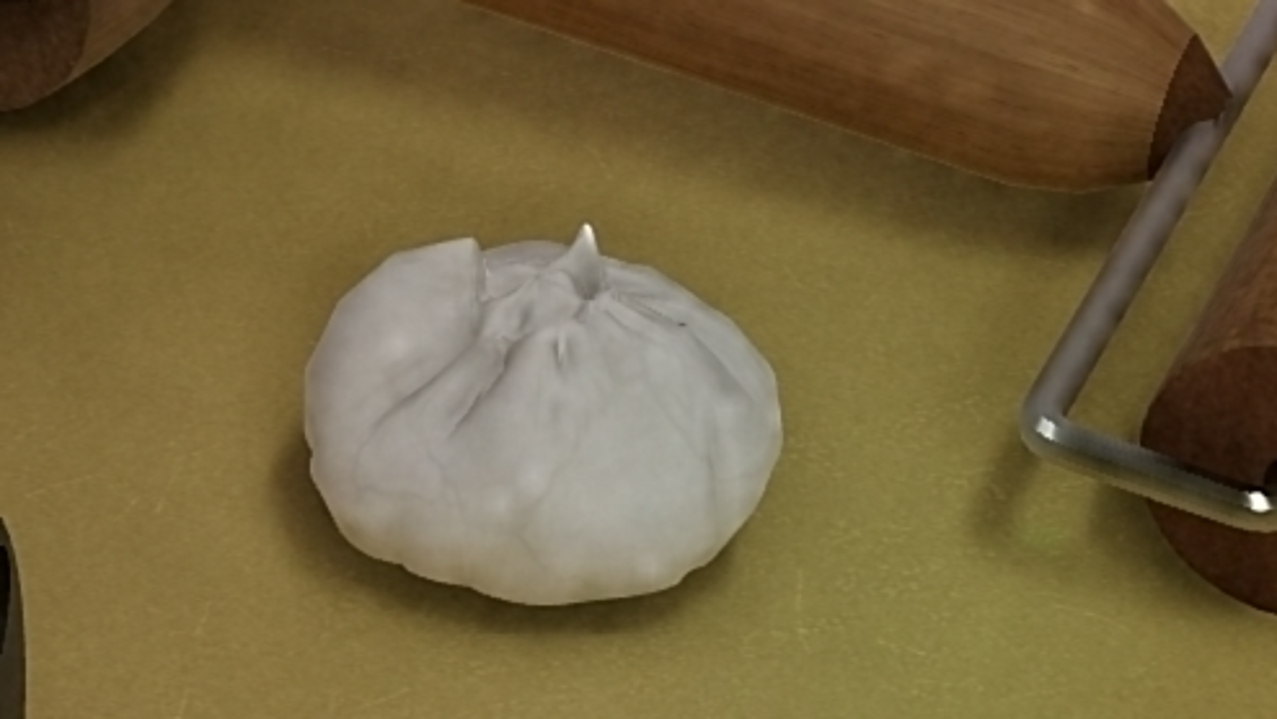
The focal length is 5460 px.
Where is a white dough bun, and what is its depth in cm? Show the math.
Position in the image: (538, 461)
Endpoints: (308, 442), (777, 393)
Apparent span = √((777 - 308)² + (442 - 393)²) = 472 px
Actual span ≈ 4.2 cm
Distance = focal length × actual span / apparent span = 5460 × 4.2 / 472 = 48.6 cm
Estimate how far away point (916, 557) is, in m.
0.498
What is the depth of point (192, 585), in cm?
48.7
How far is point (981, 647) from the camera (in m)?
0.488
